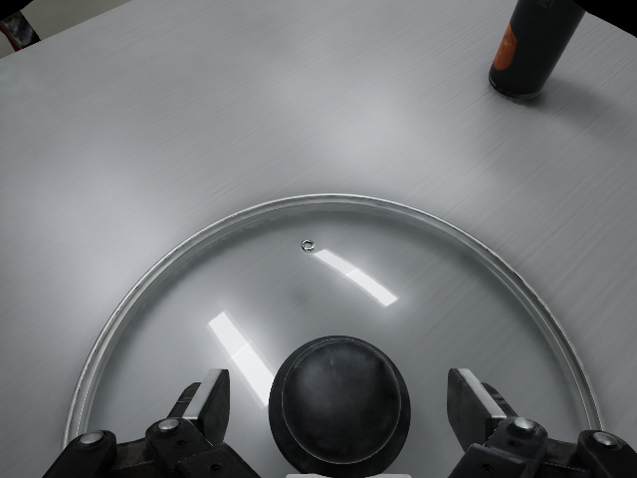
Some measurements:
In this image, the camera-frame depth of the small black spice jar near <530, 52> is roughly 11.2 in.
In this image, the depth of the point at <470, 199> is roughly 10.9 in.
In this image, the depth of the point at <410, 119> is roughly 12.2 in.
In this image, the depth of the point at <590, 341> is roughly 9.2 in.
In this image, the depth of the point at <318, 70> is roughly 13.1 in.
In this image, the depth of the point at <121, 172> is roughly 11.3 in.
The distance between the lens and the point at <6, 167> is 11.3 in.
